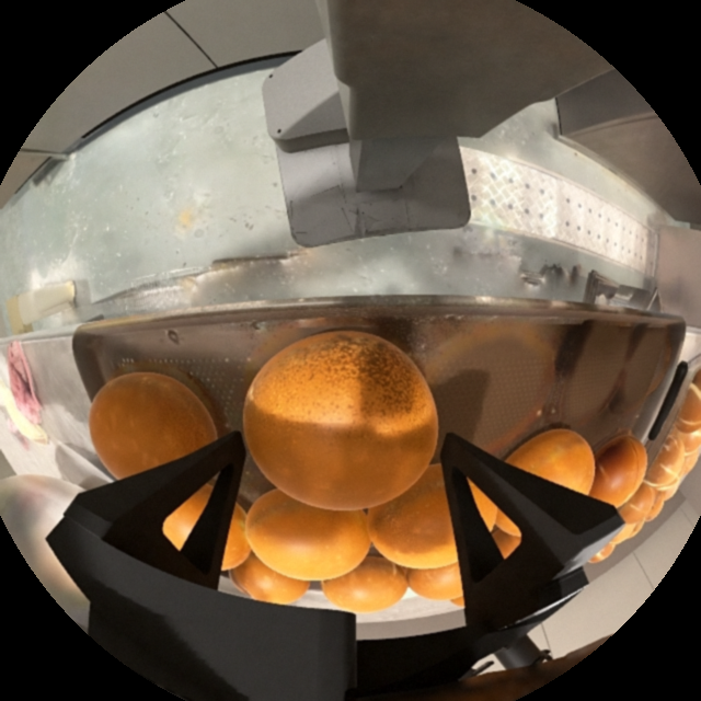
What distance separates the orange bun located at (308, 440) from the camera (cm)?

9.3cm

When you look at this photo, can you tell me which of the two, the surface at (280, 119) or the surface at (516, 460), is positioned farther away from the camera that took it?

the surface at (280, 119)

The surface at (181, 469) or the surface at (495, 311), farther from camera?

the surface at (495, 311)

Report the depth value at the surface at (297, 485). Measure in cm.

10.0cm

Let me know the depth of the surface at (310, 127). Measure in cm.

44.1cm

